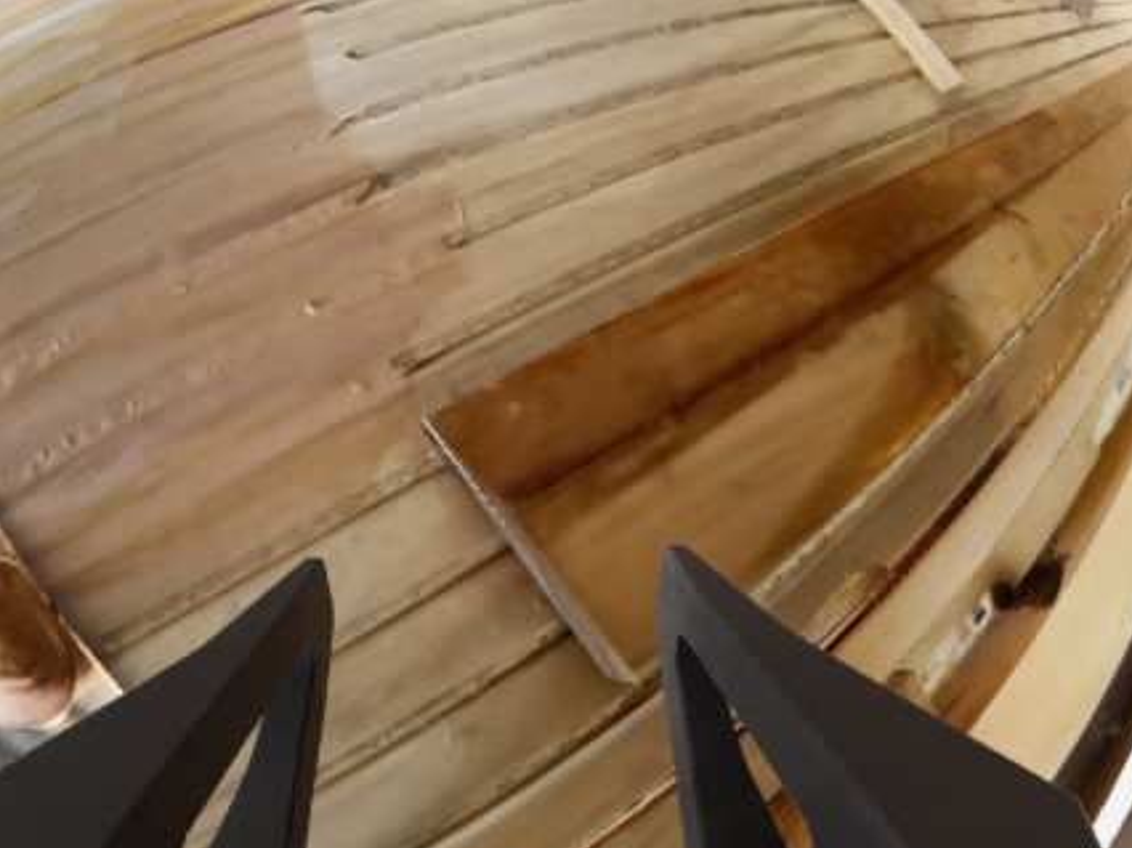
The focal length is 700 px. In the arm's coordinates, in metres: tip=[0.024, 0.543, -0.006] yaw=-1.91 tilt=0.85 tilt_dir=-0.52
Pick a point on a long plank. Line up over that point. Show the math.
Long plank: at (809, 341)
Going straight down, the gripper lands at: (432, 597)
Error right in the picture ~ 0.117 m
Error up in the picture ~ 0.080 m
Picture right, in the arm's axes = (cos(yaw), sin(yaw)) = (cos(-1.91), sin(-1.91)) = (-0.333, -0.943)
Picture up, in the arm's axes = (-sin(yaw), cos(yaw)) = (0.943, -0.333)
Move = error right * picture right + error up * picture up = 0.117 * (-0.333, -0.943) + 0.080 * (0.943, -0.333) = (0.036, -0.137) m
Target = tip + move = (0.024, 0.543) + (0.036, -0.137) = (0.060, 0.406) m
Distance to move = sqrt(0.036**2 + (-0.137)**2) = 0.142 m
Lined up before moving (within 0.02 m)? 0.142 >= 0.02, so no
